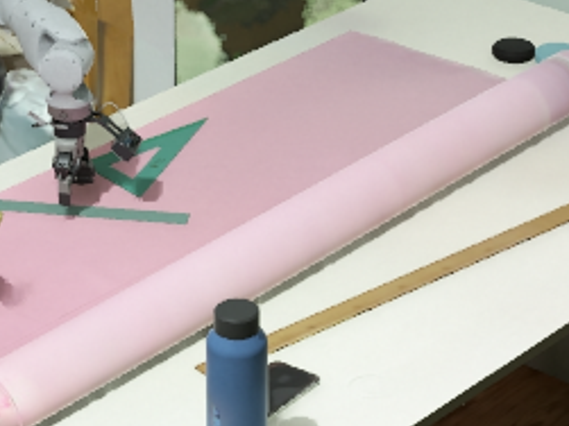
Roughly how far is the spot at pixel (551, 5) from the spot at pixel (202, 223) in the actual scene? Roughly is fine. Estimated: 1.2m.
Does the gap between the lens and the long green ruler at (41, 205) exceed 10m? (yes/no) no
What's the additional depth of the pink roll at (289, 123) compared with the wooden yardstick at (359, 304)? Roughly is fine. Depth difference is 0.6m.
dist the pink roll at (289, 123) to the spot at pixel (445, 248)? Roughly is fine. Approximately 0.6m.
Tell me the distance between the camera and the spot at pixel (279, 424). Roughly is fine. 3.4m or so.
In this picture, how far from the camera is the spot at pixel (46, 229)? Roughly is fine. Roughly 3.9m from the viewpoint.
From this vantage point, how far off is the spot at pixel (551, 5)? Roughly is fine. That's 4.9m.
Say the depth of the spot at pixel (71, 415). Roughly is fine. Around 3.4m.
